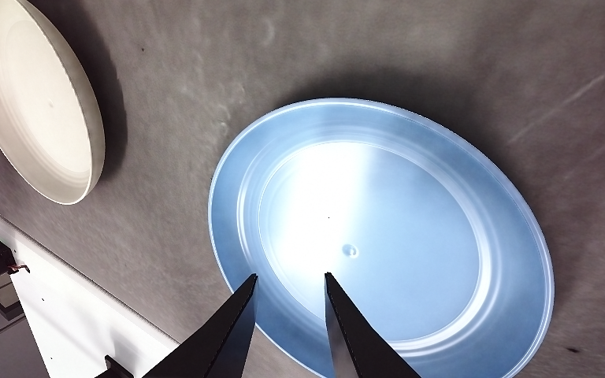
What is the depth value of the point at (179, 260)?
(A) 77.0 cm
(B) 29.9 cm
(C) 48.0 cm
Answer: (B) 29.9 cm
Find the depth of the point at (553, 314).
(A) 15.4 cm
(B) 10.0 cm
Answer: (A) 15.4 cm
Roughly how much farther back than the point at (451, 168) is the point at (376, 301)?
(A) 2.8 cm
(B) 5.5 cm
Answer: (B) 5.5 cm
depth check: the point at (138, 47) vs the point at (443, 161), which is farther
(A) the point at (443, 161)
(B) the point at (138, 47)
Answer: (B) the point at (138, 47)
How far off is the point at (346, 344) from whoever took this picture?
(A) 36.4 cm
(B) 9.1 cm
(C) 18.2 cm
Answer: (B) 9.1 cm
How far are the point at (179, 260) and the point at (443, 161) from each other?
(A) 12.0 cm
(B) 26.3 cm
(C) 5.5 cm
(D) 2.5 cm
Answer: (B) 26.3 cm
what's the real distance the point at (553, 314) to the point at (138, 47)
(A) 31.0 cm
(B) 64.1 cm
Answer: (A) 31.0 cm
